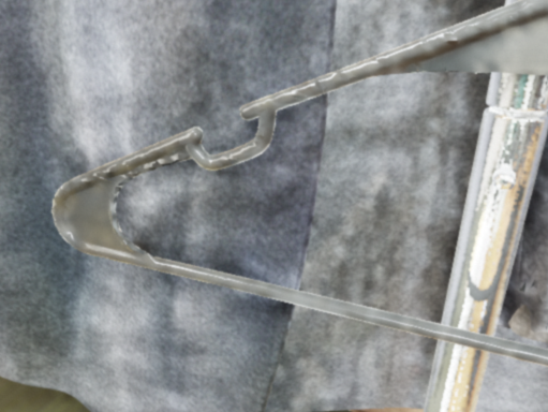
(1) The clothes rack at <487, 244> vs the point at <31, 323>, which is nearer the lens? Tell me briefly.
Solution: Closer: the clothes rack at <487, 244>
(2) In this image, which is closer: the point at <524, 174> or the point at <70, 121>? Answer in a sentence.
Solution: That would be the point at <524, 174>.
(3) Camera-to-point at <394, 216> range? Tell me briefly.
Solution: 0.322 m.
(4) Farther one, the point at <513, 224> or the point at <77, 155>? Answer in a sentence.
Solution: I think the point at <77, 155>.
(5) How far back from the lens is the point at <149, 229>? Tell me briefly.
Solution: 0.259 m.
